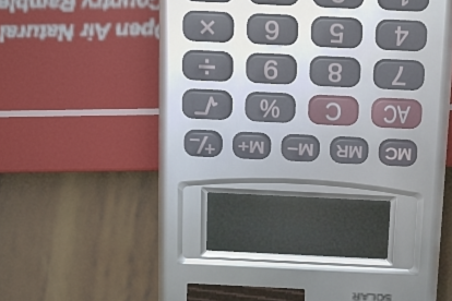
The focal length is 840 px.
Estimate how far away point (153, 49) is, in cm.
17.0
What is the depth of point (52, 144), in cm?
17.4
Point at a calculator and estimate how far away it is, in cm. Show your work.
Pixel: (320, 10)
Endpoints: (159, 116), (447, 130)
Size in the image = √((447 - 159)² + (130 - 116)²) = 288 px
Real size ≈ 5.6 cm
Distance = focal length × real size / size in the image = 840 × 5.6 / 288 = 16.3 cm
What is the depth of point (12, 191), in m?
0.215
